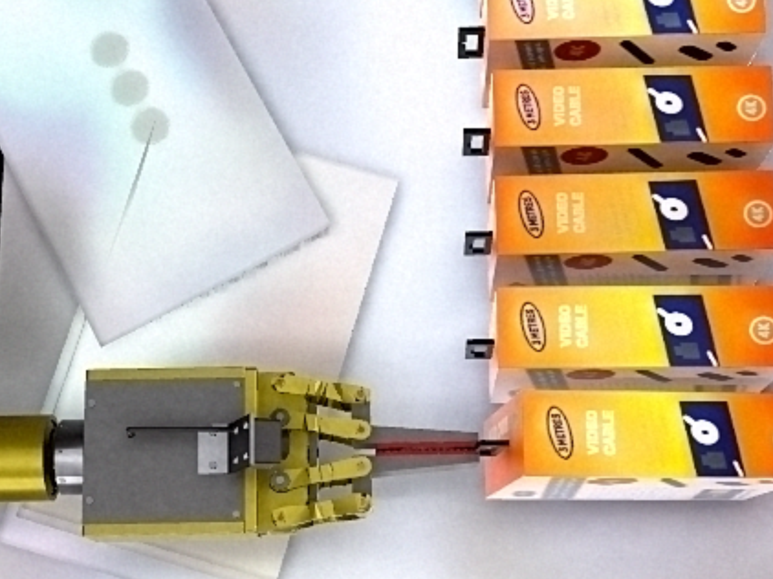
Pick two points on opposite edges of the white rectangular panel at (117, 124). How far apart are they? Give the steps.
True size ≈ 16.0 cm
Opposite edges: (14, 177), (241, 62)
Size in pixels = √((241 − 14)² + (177 − 62)²) = 254 px
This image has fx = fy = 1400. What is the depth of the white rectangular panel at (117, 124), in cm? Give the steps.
Distance = focal length × true size ÷ size in pixels = 1400 × 16.0 ÷ 254 = 88.2 cm
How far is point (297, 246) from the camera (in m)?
0.870
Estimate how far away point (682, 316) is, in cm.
76.1
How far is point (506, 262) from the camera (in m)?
0.785
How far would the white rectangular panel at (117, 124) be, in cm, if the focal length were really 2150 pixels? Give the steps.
Distance = focal length × true size ÷ size in pixels = 2150 × 16.0 ÷ 254 = 135.4 cm
